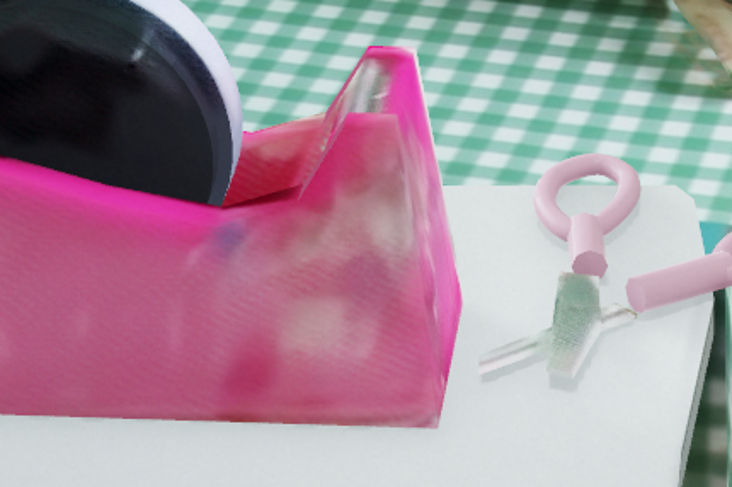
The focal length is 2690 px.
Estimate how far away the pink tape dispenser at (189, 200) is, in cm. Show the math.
Real size ≈ 10.1 cm
Edge pixels: (182, 420), (195, 15)
Size in the image = √((195 − 182)² + (420 − 15)²) = 405 px
Distance from the camera = focal length × real size / size in the image = 2690 × 10.1 / 405 = 67.1 cm
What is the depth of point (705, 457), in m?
0.956
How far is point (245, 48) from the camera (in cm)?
107.3
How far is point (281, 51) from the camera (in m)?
1.070
